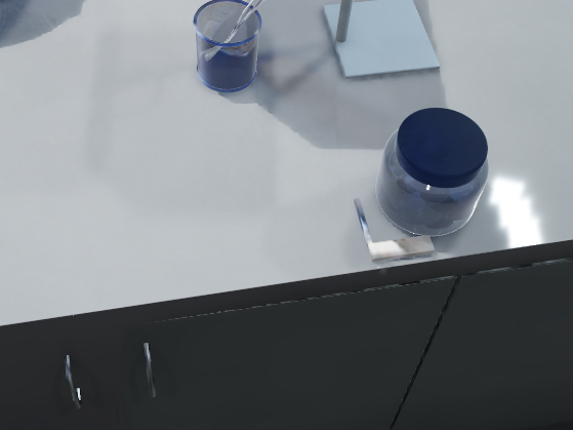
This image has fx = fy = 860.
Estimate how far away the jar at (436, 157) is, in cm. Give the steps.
Actual size: about 17.0 cm
Opposite edges: (417, 234), (449, 108)
Size in pixels = sqrt((449 - 417)^2 + (234 - 108)^2) = 130 px
Distance from the camera = focal length * actual size / size in pixels = 860 * 17.0 / 130 = 112.5 cm
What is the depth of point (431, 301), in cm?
122.7
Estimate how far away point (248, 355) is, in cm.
125.8
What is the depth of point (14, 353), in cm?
111.4
